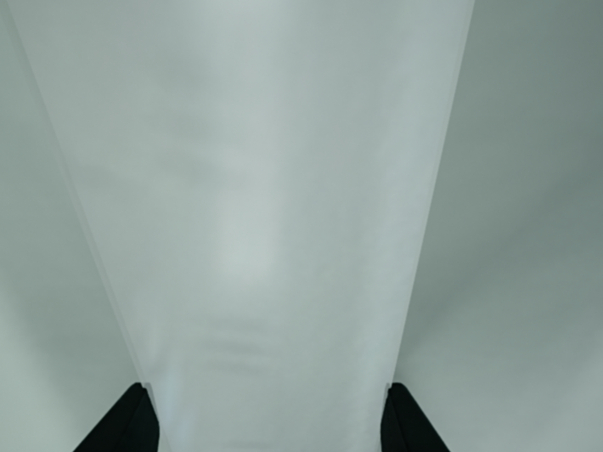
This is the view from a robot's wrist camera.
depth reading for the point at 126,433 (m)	0.088
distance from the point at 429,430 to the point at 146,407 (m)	0.048
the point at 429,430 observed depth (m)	0.088
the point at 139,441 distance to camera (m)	0.096
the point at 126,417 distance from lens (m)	0.091
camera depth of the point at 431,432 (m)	0.087
